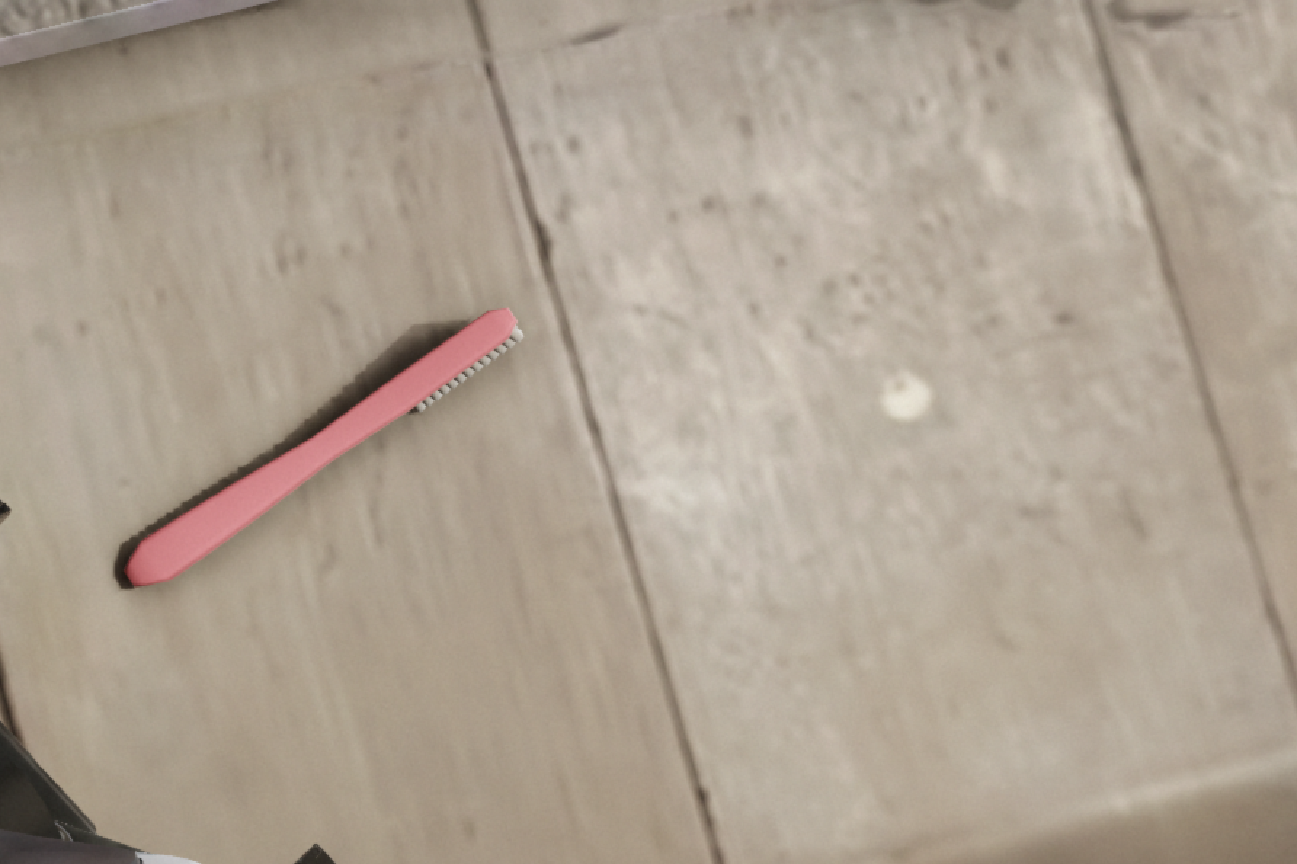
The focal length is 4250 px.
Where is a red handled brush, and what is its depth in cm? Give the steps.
Position in the image: (151, 560)
Opposite edges: (128, 578), (516, 320)
Size in the image = √((516 - 128)² + (578 - 320)²) = 466 px
Physical size ≈ 13.1 cm
Distance from the camera = focal length × physical size / size in the image = 4250 × 13.1 / 466 = 119.5 cm
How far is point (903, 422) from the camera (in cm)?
123.1
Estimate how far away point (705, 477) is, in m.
1.221
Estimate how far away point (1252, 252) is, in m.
1.252
